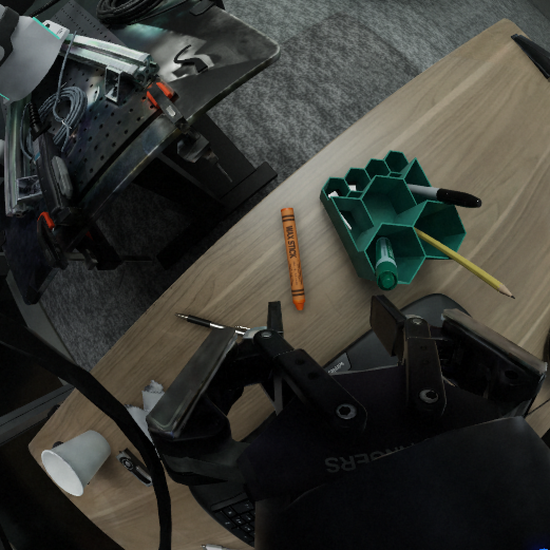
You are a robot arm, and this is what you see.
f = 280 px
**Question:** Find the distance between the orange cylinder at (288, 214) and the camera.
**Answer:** The orange cylinder at (288, 214) is at a depth of 31.1 centimeters.

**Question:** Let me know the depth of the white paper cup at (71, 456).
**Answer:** The white paper cup at (71, 456) appears at a camera distance of 28.2 centimeters.

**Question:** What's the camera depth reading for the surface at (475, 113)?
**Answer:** Seen from the camera, the surface at (475, 113) lies at a depth of 29.2 centimeters.

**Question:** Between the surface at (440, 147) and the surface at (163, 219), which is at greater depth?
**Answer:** Given the surface at (440, 147) and the surface at (163, 219), the farther one from the lens is the surface at (163, 219).

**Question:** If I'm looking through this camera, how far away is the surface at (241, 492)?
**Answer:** The surface at (241, 492) has a depth from the camera of 31.6 centimeters.

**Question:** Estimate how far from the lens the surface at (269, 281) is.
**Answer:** The distance between the lens and the surface at (269, 281) is 33.1 centimeters.

